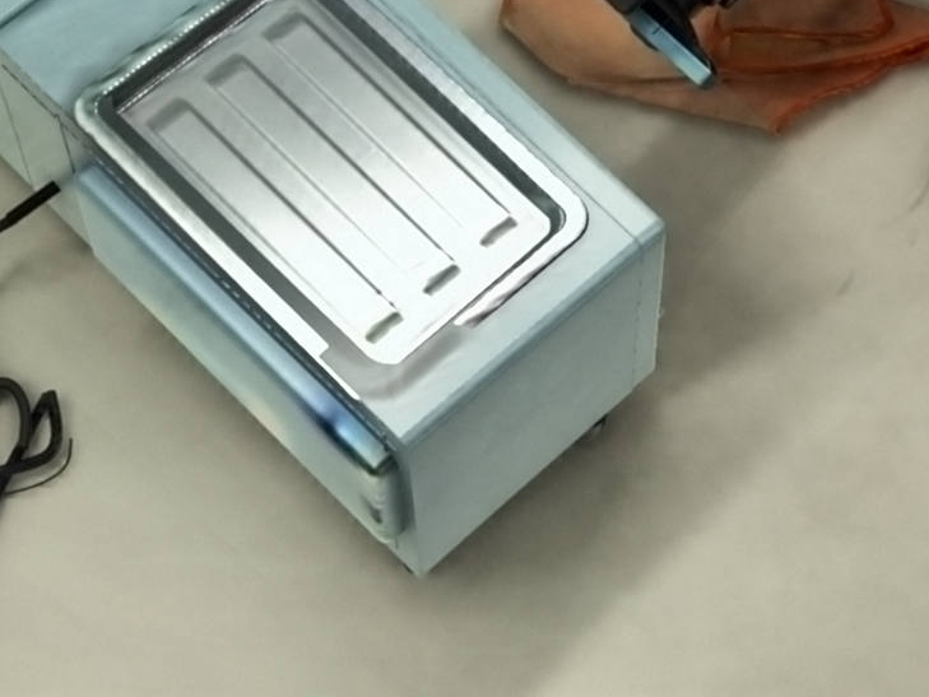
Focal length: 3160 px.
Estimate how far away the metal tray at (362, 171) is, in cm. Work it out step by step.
Physical size ≈ 15.4 cm
Edges: (224, 271), (434, 61)
Size in the image = √((434 − 224)² + (271 − 61)²) = 297 px
Depth = focal length × physical size ÷ size in the image = 3160 × 15.4 ÷ 297 = 163.9 cm
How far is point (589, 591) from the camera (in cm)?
167.4
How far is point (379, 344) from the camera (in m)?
1.530
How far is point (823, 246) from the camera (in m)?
1.779
